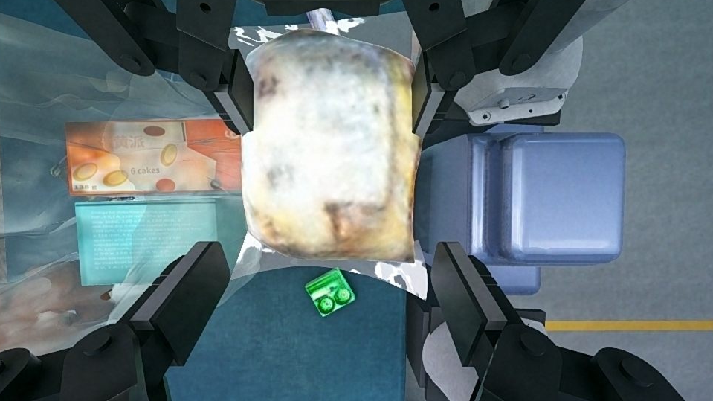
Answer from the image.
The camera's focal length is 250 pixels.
The planar move that aligns the end effector with the surface at (279, 117) is 2.3 centimetres left and 4.7 centimetres up.
The surface at (76, 170) lies to the gripper's left.
To line up with the surface at (289, 99), the gripper must shift left.
Aiming the end effector at the surface at (289, 99) requires, in the camera image, a move up.
